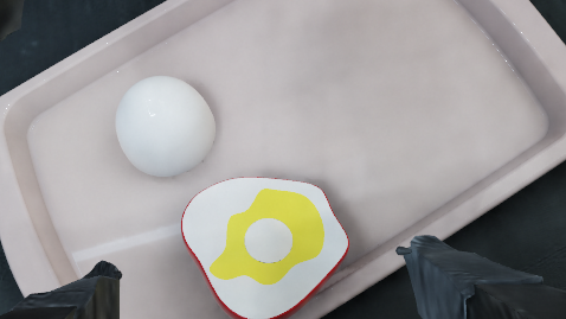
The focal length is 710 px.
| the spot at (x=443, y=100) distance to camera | 28.2 centimeters. |
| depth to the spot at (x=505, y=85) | 28.1 centimeters. |
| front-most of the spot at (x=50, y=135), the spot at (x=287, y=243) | The spot at (x=287, y=243). |
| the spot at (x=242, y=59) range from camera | 30.0 centimeters. |
